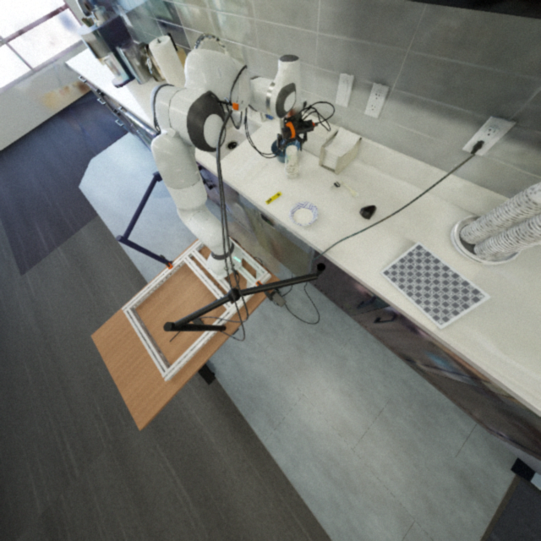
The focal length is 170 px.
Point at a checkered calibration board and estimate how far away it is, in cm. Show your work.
Location: (430, 286)
Edges: (415, 306), (452, 266)
Size in the image = sqrt((452 - 415)^2 + (306 - 266)^2) = 54 px
Real size: about 20.6 cm
Depth = focal length * real size / size in the image = 170 * 20.6 / 54 = 64.9 cm
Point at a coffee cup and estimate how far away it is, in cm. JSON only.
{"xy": [290, 167], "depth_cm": 95.9}
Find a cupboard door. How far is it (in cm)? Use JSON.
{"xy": [494, 405], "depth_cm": 80.8}
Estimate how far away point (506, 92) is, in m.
0.53
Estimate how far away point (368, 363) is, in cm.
139.1
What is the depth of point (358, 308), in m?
1.00
